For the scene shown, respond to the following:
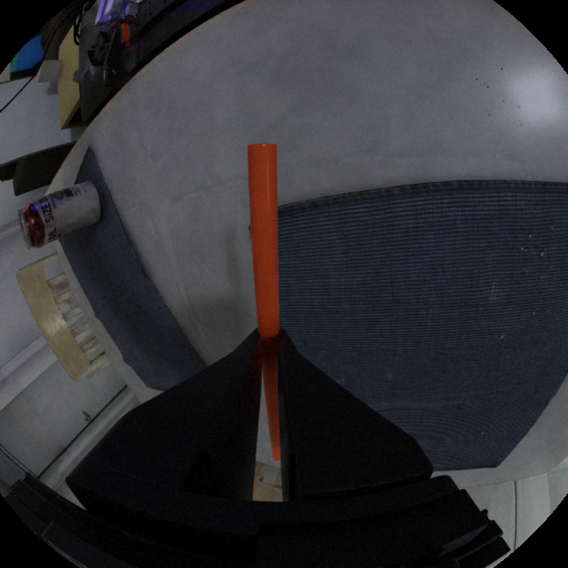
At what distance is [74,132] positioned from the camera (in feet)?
2.84

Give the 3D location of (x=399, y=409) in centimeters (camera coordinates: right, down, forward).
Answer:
(13.0, 14.1, 22.6)

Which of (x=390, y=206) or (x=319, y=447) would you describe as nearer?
(x=319, y=447)

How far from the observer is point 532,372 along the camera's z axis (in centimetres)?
14.3

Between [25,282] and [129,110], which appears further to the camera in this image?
[25,282]

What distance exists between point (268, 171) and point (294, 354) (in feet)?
0.17

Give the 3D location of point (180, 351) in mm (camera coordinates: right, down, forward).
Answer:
(-159, 105, 342)

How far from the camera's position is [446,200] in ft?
0.42

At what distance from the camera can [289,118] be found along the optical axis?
14.6 cm

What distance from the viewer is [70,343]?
565 millimetres

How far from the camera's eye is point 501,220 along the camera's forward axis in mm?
116

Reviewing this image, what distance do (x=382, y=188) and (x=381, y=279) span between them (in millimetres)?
67

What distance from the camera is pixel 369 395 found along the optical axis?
233mm

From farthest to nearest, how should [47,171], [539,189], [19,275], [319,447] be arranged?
[47,171] → [19,275] → [539,189] → [319,447]

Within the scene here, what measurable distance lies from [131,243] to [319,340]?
0.868 feet

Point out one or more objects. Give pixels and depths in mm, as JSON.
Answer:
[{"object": "placemat", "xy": [106, 281], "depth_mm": 352}, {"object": "chair", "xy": [68, 348], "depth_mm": 559}, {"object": "orange straw", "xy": [261, 176], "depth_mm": 61}]

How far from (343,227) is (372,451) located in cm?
15.5

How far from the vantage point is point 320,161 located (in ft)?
0.51
